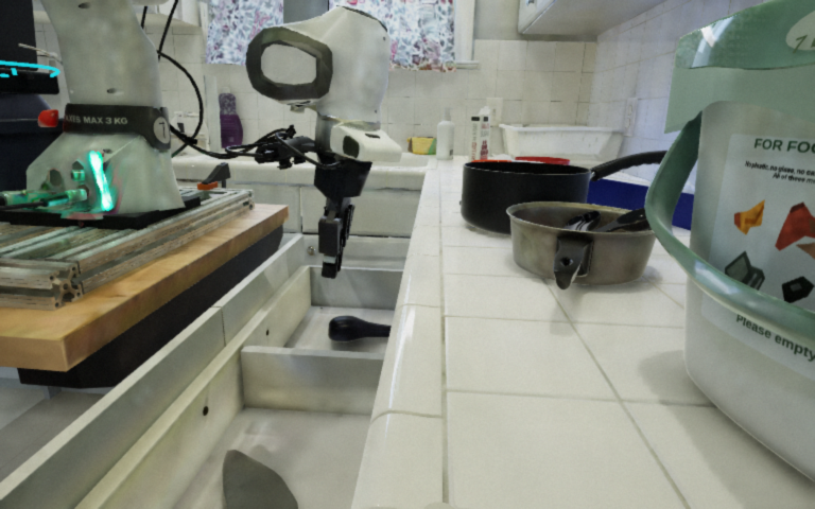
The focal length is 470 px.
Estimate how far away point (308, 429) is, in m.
0.531
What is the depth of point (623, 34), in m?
1.579
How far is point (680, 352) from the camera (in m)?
0.340
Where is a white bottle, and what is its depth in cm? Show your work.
Position in the image: (446, 140)
Edges: (444, 159), (447, 107)
Size in the image = √((447 − 444)² + (159 − 107)²) = 52 px
Actual size ≈ 18.9 cm
Depth = focal length × actual size / size in the image = 470 × 18.9 / 52 = 170.8 cm
